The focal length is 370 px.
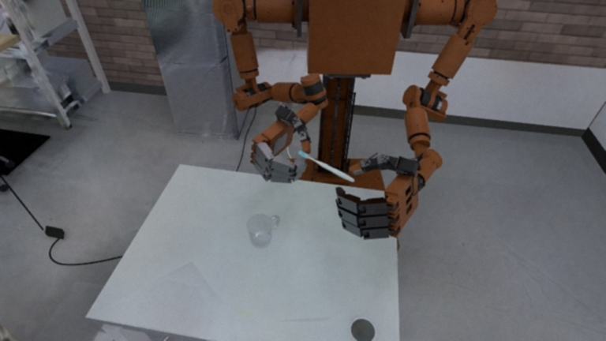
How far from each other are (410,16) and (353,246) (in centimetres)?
74.5

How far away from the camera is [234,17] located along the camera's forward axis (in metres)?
1.134

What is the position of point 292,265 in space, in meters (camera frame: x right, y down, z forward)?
(-0.031, 0.280, 1.075)

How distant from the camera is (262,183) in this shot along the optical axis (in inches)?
52.03

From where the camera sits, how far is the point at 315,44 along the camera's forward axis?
121.1 cm

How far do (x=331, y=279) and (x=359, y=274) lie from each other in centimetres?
8.6

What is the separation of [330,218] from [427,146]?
38.8 cm

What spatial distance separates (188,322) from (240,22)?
0.961m

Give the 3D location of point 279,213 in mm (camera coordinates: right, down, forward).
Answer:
(-78, 144, 1220)

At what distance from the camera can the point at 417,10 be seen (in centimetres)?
115.3

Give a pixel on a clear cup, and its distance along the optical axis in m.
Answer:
(256, 231), 1.147 m

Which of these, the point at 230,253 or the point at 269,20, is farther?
the point at 269,20

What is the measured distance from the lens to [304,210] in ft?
4.043

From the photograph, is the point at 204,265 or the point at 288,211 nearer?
the point at 204,265

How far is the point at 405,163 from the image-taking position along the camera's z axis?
914mm

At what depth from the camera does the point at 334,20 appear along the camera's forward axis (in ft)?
3.796

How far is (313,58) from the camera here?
4.078 ft

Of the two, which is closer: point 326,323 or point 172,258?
point 326,323
